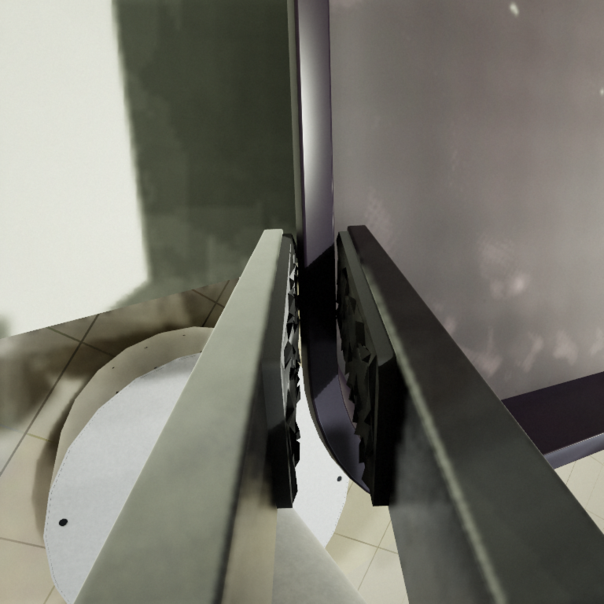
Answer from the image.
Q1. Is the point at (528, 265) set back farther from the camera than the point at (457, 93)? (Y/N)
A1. Y

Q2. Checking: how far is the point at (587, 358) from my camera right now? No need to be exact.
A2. 16 centimeters

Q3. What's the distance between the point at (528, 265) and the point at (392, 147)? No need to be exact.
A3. 6 centimeters

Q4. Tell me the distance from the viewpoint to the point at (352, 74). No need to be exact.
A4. 10 centimeters

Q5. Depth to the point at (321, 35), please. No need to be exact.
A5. 8 centimeters

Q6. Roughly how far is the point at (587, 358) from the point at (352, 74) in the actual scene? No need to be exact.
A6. 14 centimeters

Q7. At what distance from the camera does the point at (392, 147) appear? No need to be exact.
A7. 11 centimeters

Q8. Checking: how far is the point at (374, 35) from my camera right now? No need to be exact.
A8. 10 centimeters

